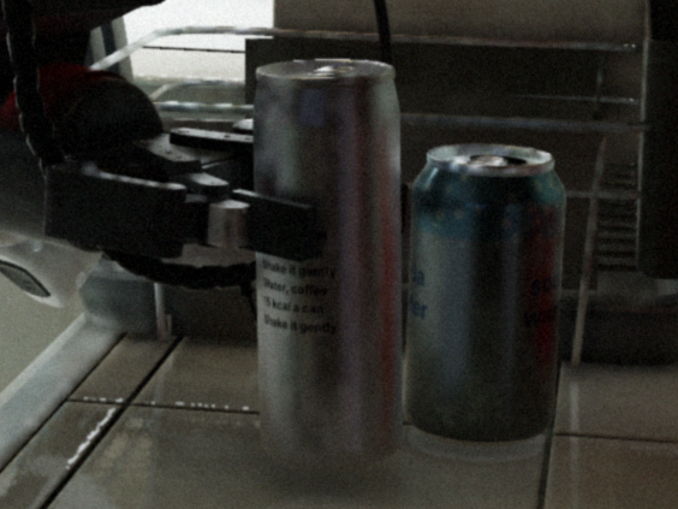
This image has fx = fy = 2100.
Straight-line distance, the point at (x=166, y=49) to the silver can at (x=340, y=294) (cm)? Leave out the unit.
66.5

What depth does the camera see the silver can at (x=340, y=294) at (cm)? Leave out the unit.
80.3

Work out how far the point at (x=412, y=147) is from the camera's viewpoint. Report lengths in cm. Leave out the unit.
99.2

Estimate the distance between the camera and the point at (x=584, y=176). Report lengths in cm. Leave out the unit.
98.6

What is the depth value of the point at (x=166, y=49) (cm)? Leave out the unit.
143.8

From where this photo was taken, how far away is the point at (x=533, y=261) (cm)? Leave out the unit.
87.8

